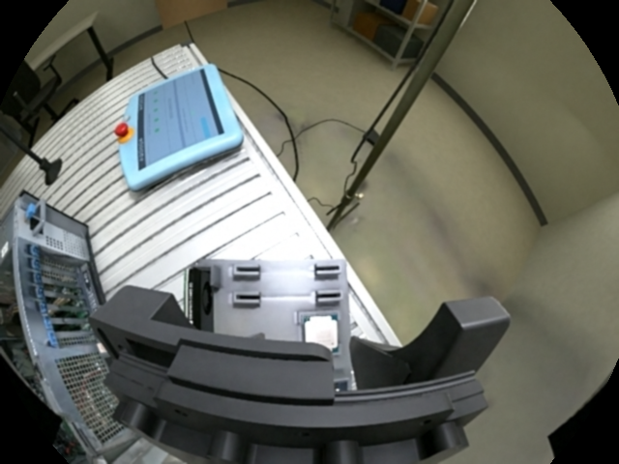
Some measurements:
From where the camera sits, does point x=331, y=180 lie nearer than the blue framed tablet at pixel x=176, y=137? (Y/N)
N
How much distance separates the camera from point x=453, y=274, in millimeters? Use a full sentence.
In this image, the depth of point x=453, y=274 is roughly 1157 millimeters.
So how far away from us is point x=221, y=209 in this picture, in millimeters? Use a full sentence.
The camera depth at point x=221, y=209 is 338 millimeters.
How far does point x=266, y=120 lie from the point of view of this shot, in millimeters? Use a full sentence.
Point x=266, y=120 sits 1309 millimeters from the camera.
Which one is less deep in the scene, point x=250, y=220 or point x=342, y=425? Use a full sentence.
Of point x=250, y=220 and point x=342, y=425, the one in front from the camera's view is point x=342, y=425.
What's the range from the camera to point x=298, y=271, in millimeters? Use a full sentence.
Point x=298, y=271 is at a depth of 319 millimeters.
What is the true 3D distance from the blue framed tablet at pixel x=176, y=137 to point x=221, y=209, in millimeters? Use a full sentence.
distance from the blue framed tablet at pixel x=176, y=137 to point x=221, y=209 is roughly 148 millimeters
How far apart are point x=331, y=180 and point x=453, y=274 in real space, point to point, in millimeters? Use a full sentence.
The actual distance between point x=331, y=180 and point x=453, y=274 is close to 901 millimeters.
